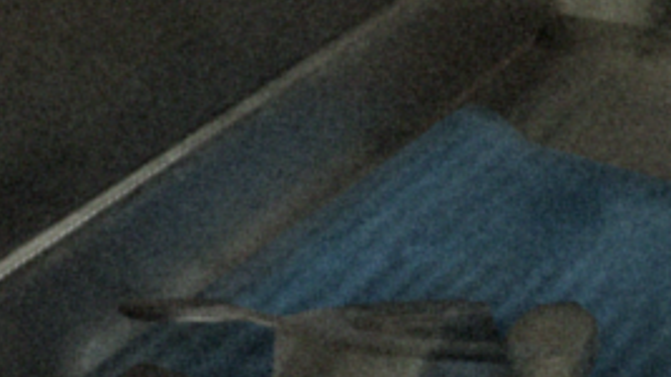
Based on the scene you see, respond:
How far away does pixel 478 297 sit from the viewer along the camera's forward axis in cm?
40.2

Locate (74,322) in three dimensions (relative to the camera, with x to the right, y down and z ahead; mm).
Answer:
(-58, 30, 358)

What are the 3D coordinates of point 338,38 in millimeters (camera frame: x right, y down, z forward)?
(1, -40, 436)

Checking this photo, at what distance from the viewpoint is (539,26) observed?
541mm

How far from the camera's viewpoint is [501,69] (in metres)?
0.519

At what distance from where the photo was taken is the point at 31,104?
36.1 centimetres

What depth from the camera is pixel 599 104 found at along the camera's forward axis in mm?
503

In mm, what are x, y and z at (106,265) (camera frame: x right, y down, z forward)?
(-51, 17, 364)

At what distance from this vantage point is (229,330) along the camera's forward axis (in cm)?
38.2

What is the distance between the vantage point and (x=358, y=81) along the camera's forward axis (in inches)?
17.50

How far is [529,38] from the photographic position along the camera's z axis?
536 mm

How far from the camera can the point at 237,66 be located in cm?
41.4
